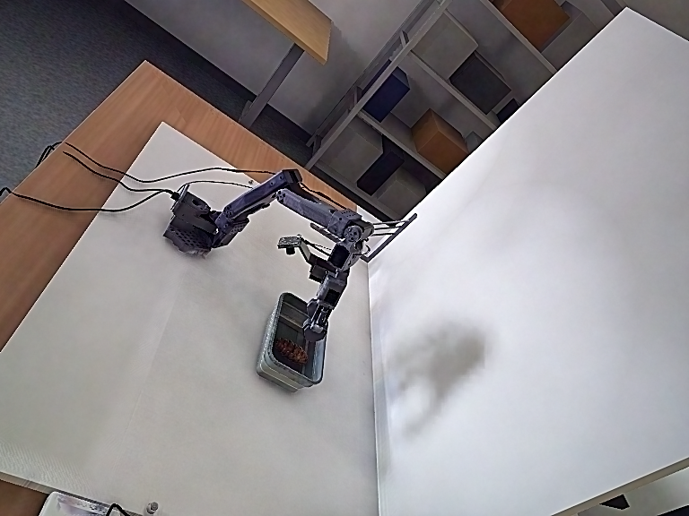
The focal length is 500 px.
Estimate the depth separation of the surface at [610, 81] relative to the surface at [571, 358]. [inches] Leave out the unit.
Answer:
8.8
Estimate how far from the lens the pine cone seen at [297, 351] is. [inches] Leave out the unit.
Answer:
35.0
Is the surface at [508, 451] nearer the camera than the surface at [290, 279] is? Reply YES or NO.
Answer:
YES
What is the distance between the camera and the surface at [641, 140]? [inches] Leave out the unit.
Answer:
30.3
